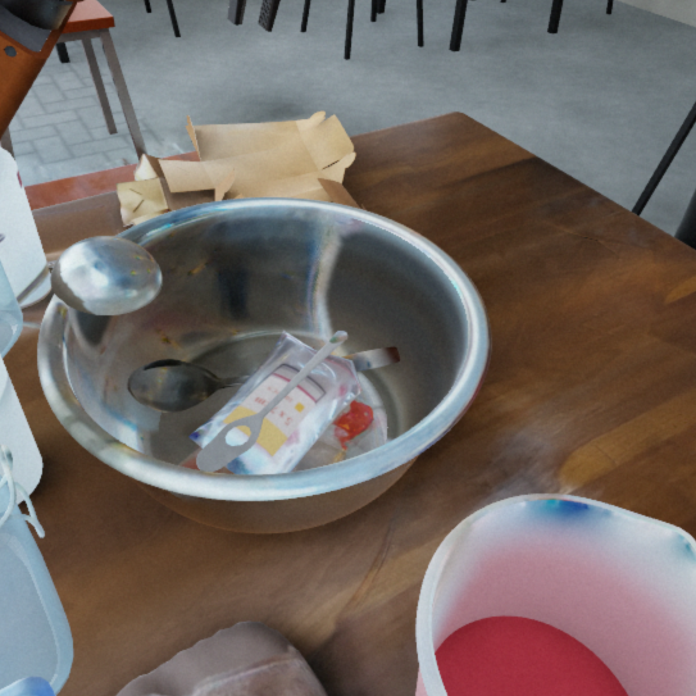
Query: Could you estimate how far the stool seen at (x=91, y=23) is from the camera, in cm?
Result: 155.8 centimeters
Query: I need the actual distance from the flattened cardboard box seen at (x=237, y=158) to the steel ladle seen at (x=110, y=286), not the on-screen one. In cm, please.
Result: 36.2 centimeters
Query: What depth would a depth sensor at the camera report for the flattened cardboard box seen at (x=237, y=158), in cm?
Result: 69.5 centimeters
Query: The spot at pixel (x=583, y=638) or the stirring spoon seen at (x=213, y=459): which one is nearer the camera?
Result: the spot at pixel (x=583, y=638)
Query: From where this photo was taken, how far away is the steel ladle seen at (x=110, y=286), in cm?
Result: 37.6 centimeters
